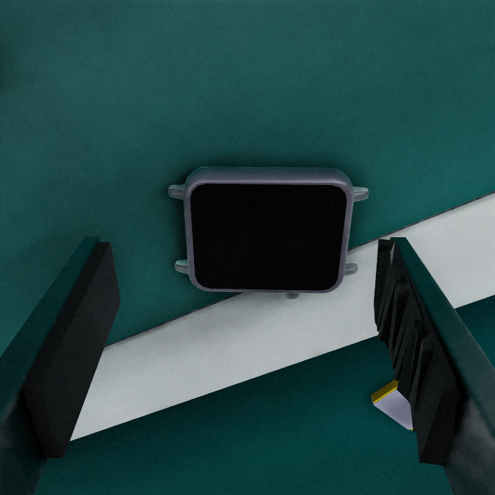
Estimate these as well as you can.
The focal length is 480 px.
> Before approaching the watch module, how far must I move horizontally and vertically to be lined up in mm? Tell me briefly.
It needs 9 millimetres right and 1 millimetre up.
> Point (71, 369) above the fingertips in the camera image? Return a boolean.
False.
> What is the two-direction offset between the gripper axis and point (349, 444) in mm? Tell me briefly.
About 44 millimetres right and 108 millimetres down.
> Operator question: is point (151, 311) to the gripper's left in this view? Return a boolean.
True
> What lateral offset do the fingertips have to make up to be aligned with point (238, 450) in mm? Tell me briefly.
Around 3 millimetres left.
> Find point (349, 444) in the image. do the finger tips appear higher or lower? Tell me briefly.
In the image, the finger tips appear higher than point (349, 444).
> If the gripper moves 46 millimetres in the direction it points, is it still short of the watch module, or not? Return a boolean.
False
